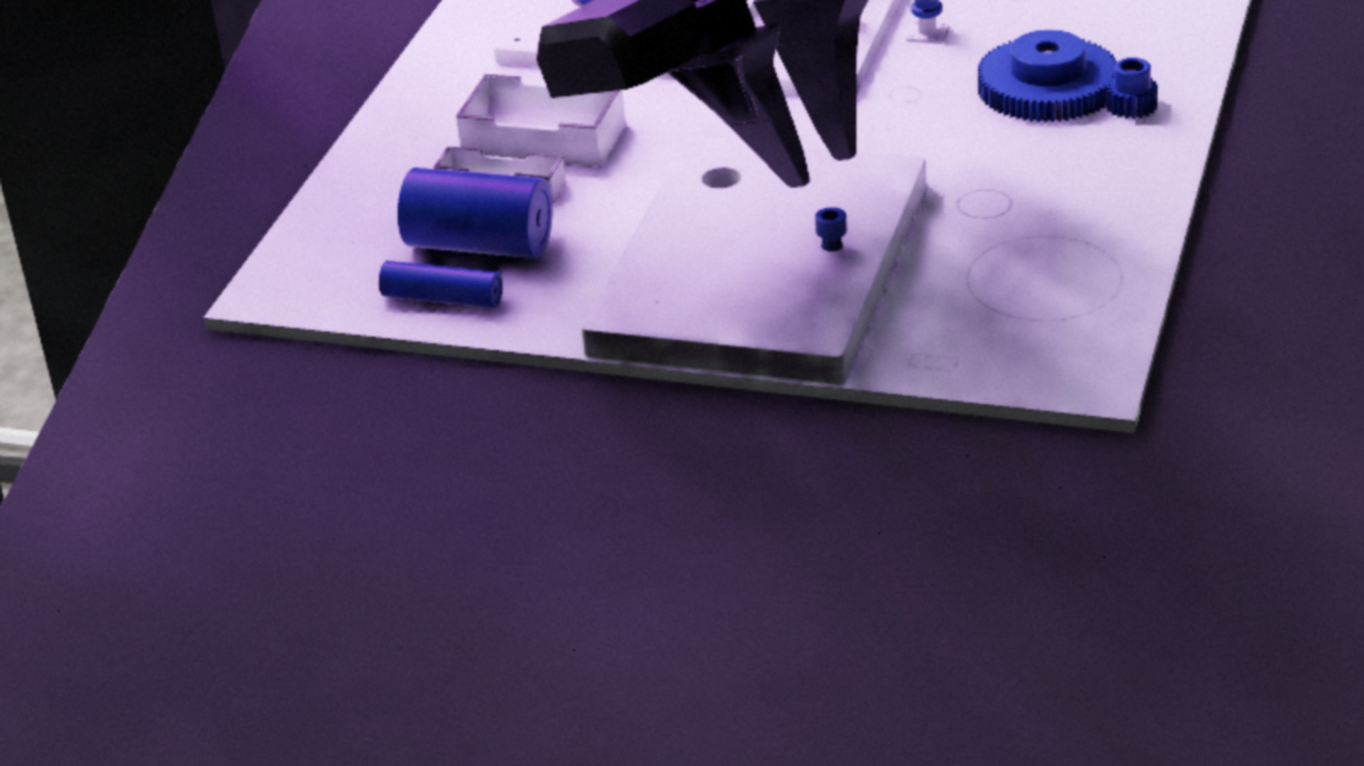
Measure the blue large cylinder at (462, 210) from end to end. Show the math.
Actual size ≈ 6.6 cm
Edges: (397, 205), (552, 219)
Apparent size = √((552 − 397)² + (219 − 205)²) = 156 px
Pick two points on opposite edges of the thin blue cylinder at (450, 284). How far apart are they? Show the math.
Actual size ≈ 5.2 cm
Edges: (379, 277), (502, 290)
Apparent size = √((502 − 379)² + (290 − 277)²) = 124 px
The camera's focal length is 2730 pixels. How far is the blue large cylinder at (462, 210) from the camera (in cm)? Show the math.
Distance = focal length × actual size ÷ apparent size = 2730 × 6.6 ÷ 156 = 115.5 cm
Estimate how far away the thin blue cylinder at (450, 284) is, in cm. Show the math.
Distance = focal length × actual size ÷ apparent size = 2730 × 5.2 ÷ 124 = 114.5 cm
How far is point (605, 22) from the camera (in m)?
1.01
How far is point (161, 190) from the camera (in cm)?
147.9
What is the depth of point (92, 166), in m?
1.48
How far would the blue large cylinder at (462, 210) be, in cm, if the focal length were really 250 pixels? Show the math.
Distance = focal length × actual size ÷ apparent size = 250 × 6.6 ÷ 156 = 10.6 cm
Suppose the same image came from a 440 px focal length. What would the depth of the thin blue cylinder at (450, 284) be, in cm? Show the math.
Distance = focal length × actual size ÷ apparent size = 440 × 5.2 ÷ 124 = 18.5 cm
